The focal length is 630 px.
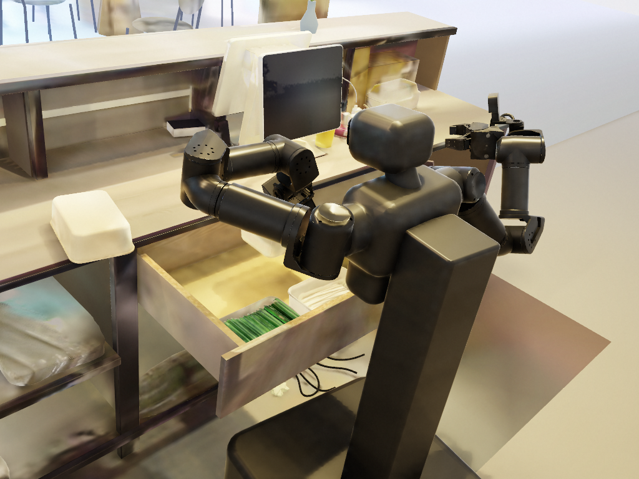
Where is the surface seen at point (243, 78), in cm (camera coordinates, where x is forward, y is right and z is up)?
(207.6, -25.0, 52.9)

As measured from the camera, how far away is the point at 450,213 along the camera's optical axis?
4.555 ft

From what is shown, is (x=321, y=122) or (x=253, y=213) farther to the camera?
(x=321, y=122)

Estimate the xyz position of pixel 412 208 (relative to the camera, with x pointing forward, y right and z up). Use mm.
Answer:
(1286, 190, 63)

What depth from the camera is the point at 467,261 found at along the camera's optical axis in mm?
1228

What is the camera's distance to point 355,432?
1.59 m

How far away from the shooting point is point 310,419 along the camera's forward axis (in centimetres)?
187.0

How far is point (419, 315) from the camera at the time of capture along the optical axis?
1299 millimetres

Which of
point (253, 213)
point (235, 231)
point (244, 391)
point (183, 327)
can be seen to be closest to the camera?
point (253, 213)

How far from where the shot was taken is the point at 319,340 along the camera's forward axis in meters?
1.60

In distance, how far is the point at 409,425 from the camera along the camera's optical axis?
4.761 feet

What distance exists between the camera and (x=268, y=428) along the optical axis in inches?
71.59

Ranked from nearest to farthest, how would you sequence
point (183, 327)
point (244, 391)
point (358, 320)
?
1. point (244, 391)
2. point (183, 327)
3. point (358, 320)

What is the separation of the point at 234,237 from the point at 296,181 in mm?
530

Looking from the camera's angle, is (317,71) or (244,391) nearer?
(244,391)

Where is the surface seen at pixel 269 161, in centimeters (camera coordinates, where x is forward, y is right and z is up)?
(143.3, -11.4, 17.8)

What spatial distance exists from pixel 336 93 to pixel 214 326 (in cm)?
100.9

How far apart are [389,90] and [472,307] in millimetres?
1449

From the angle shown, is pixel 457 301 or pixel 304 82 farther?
pixel 304 82

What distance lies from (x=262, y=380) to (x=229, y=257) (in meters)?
0.53

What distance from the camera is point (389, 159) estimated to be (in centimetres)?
129.0

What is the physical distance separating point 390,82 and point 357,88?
7.04 inches

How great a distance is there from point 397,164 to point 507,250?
0.55 metres
